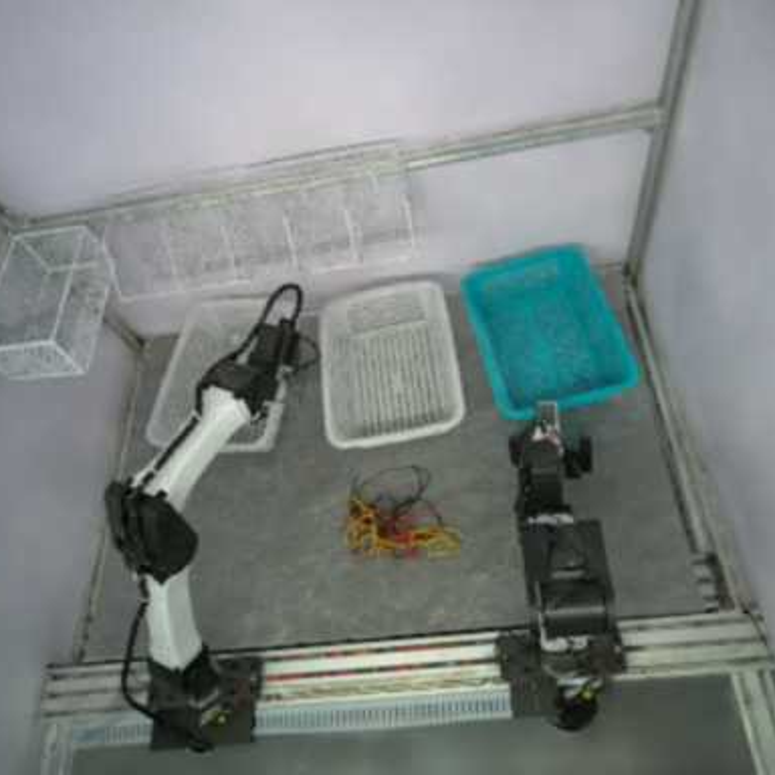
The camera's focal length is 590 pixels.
the teal plastic basket @ x=469, y=285 physical width - 0.26 metres
the white plastic basket @ x=338, y=313 width, estimated - 0.27 metres
the white mesh hanging basket @ x=1, y=293/the white plastic basket @ x=338, y=313 farther from lens - the white plastic basket
point-to-point distance the white plastic basket @ x=338, y=313–the white mesh hanging basket @ x=1, y=293 - 0.61 metres
